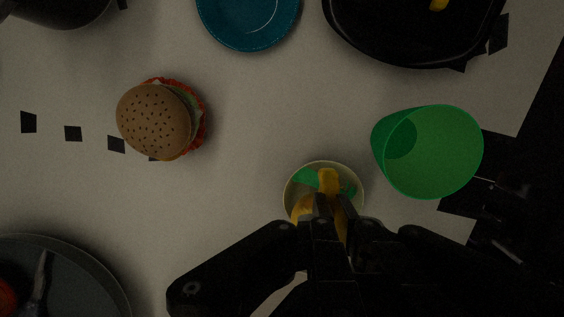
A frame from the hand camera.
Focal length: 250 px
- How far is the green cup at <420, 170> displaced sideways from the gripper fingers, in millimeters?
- 103 mm to the right or so.
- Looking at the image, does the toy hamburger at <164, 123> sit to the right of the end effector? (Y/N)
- N.
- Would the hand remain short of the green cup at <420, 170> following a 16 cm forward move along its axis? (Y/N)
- N.
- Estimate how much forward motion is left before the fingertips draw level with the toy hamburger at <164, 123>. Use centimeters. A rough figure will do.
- Around 6 cm forward.
